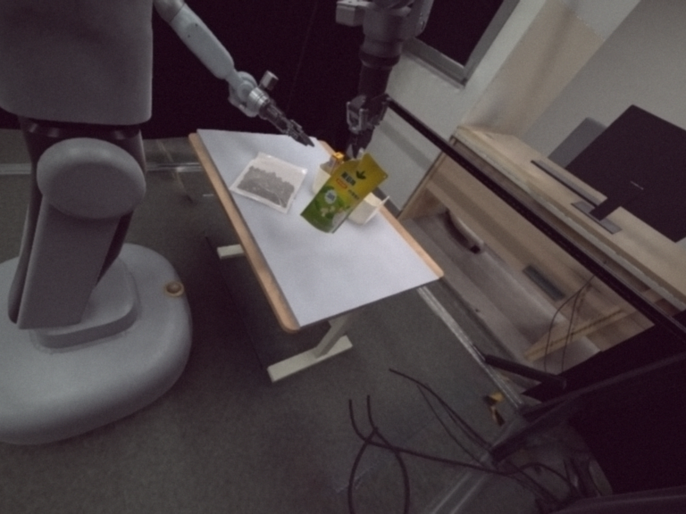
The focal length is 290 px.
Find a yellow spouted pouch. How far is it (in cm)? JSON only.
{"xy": [338, 198], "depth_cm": 68.4}
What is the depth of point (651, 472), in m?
1.193
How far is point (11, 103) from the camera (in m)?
0.387
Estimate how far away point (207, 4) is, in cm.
156.6
